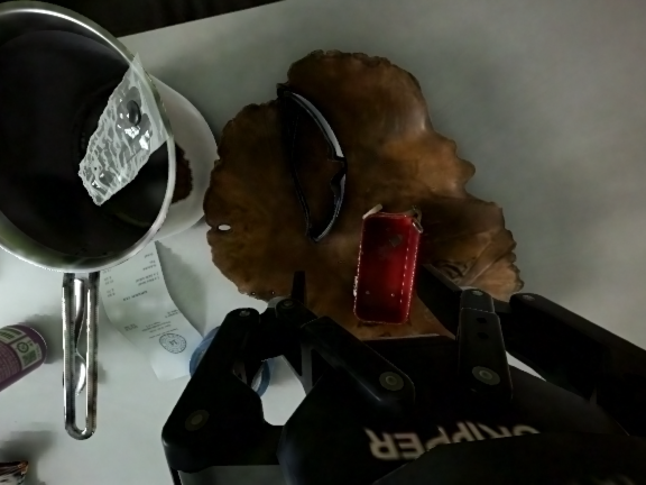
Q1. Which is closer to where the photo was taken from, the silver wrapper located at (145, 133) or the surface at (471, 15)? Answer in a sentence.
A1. Of the two, the silver wrapper located at (145, 133) and the surface at (471, 15), the one nearest the camera is the silver wrapper located at (145, 133).

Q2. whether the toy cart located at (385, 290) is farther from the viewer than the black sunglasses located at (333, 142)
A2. Yes

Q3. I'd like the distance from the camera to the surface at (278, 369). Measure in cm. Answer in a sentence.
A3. In camera coordinates, the surface at (278, 369) has a depth of 32.1 cm.

